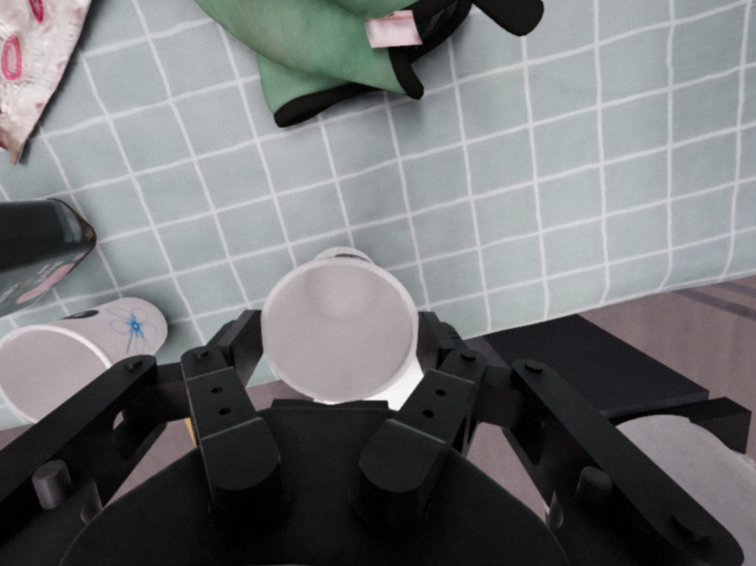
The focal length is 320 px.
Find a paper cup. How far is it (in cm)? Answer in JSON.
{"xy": [336, 306], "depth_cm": 22.6}
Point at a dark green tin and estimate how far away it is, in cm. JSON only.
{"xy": [3, 257], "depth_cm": 18.3}
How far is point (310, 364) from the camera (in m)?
0.176
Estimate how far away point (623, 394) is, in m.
0.315
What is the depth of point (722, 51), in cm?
21.8
